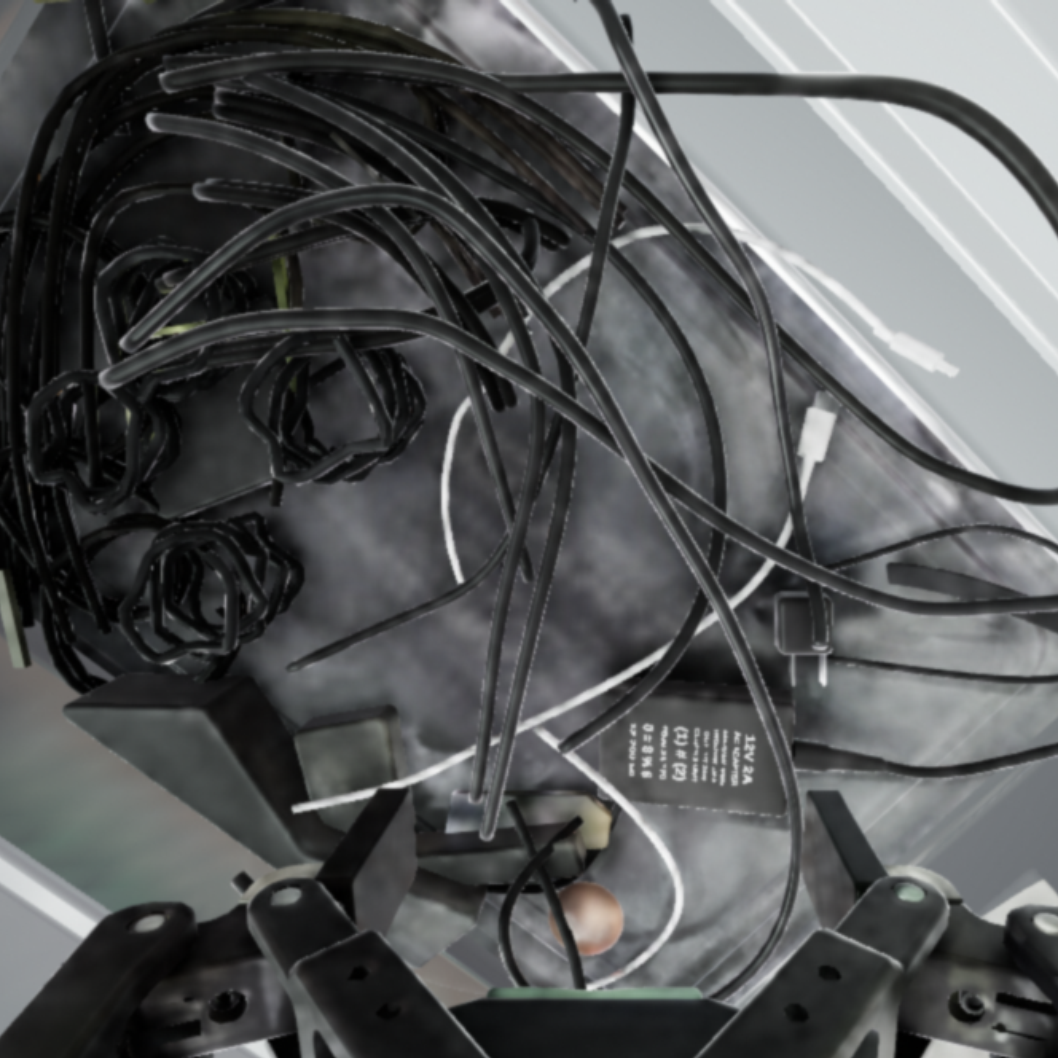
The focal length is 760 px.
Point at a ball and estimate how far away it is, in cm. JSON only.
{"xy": [590, 920], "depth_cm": 32.4}
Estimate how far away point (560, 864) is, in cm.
34.0
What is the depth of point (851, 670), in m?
0.340
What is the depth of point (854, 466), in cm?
31.6
